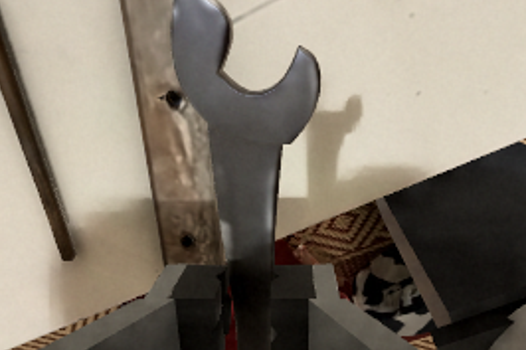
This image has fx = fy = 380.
<question>What movement along the gripper's own three axes takes its tips to the thin metal rod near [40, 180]? Reply in plain English.</question>
<answer>It needs 109 millimetres to the left, 3 millimetres up and 87 millimetres forward.</answer>
